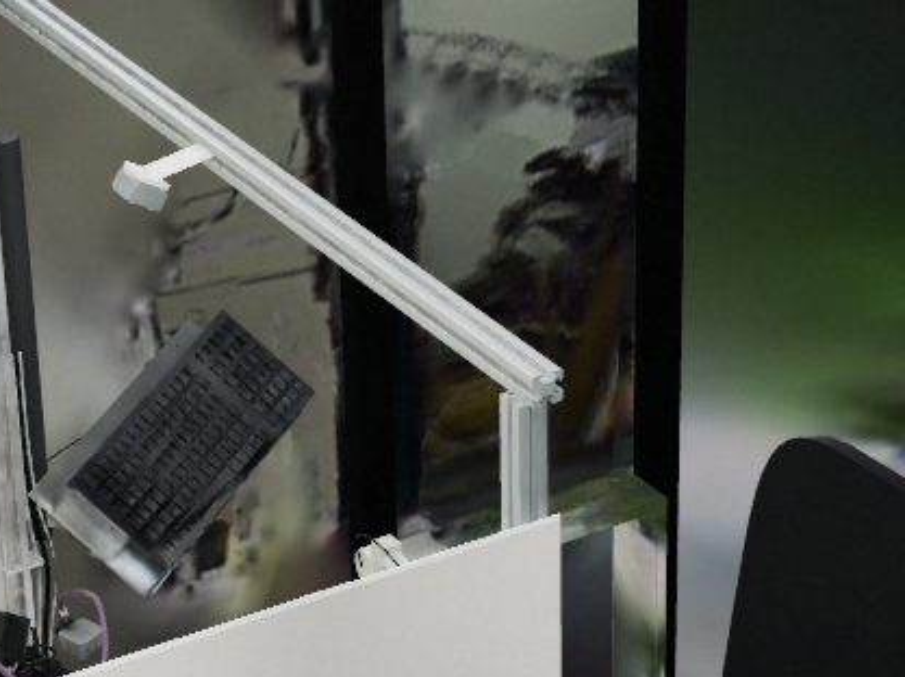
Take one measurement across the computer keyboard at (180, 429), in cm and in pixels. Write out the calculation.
True span ≈ 15.7 cm
Edges: (143, 396), (240, 482)
Apparent span = √((240 - 143)² + (482 - 396)²) = 130 px
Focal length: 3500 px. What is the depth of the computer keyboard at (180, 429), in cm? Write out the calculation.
Depth = focal length × true span / apparent span = 3500 × 15.7 / 130 = 422.7 cm
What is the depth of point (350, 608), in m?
2.926
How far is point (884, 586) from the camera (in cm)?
410.2
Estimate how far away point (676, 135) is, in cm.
522.4
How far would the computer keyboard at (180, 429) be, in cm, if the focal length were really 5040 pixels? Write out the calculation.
Depth = focal length × true span / apparent span = 5040 × 15.7 / 130 = 608.7 cm
